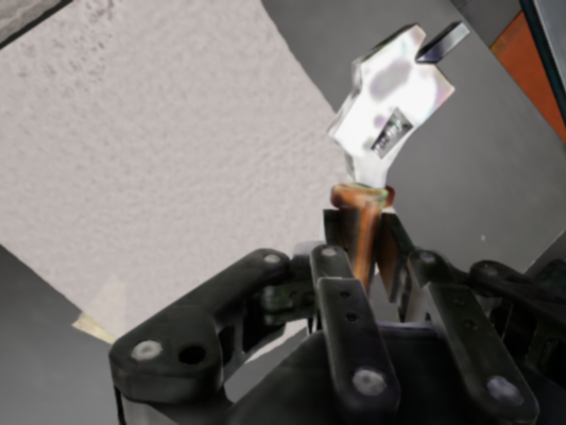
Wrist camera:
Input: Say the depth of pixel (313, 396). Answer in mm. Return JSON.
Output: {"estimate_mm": 78}
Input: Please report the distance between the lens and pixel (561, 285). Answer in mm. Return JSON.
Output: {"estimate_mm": 1179}
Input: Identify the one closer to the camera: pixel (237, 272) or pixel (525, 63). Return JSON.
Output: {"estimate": "pixel (237, 272)"}
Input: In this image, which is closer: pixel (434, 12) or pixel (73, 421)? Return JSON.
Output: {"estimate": "pixel (434, 12)"}
